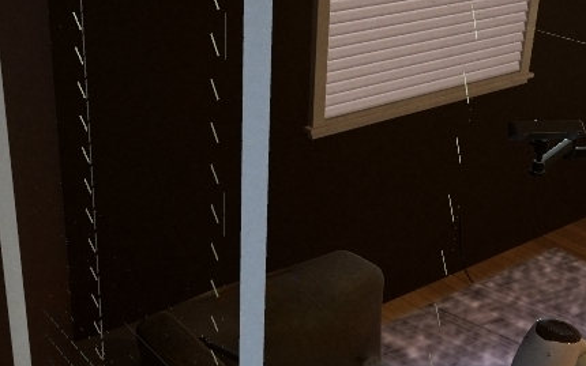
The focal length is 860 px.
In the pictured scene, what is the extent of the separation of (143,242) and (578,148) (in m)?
1.434

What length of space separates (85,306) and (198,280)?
0.433m

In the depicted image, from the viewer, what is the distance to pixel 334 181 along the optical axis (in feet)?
10.893

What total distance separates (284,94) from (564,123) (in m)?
1.280

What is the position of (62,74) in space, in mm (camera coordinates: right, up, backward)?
(-662, 313, -2459)

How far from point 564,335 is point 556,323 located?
0.034 m

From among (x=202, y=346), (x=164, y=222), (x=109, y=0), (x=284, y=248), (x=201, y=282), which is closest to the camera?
(x=202, y=346)

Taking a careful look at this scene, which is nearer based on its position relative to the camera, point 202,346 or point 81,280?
point 202,346

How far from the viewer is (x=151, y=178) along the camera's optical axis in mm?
2785

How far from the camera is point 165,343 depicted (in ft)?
6.244

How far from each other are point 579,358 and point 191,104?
1.703m

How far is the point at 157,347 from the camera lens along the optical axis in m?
1.903

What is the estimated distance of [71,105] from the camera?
251.4 cm

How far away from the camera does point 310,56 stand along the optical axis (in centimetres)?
301.7

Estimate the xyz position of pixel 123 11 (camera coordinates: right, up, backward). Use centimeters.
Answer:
(-49.7, 50.2, -250.8)

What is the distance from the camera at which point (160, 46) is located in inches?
103.46

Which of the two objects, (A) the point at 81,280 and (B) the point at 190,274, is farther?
(B) the point at 190,274

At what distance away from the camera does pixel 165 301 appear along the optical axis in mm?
3007

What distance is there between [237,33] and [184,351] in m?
1.252

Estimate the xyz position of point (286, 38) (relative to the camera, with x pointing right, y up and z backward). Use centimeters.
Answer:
(-2.1, 49.1, -292.4)

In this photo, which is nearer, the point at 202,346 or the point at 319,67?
the point at 202,346

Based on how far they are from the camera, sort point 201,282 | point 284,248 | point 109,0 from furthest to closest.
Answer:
point 284,248
point 201,282
point 109,0

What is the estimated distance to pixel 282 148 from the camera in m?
3.093
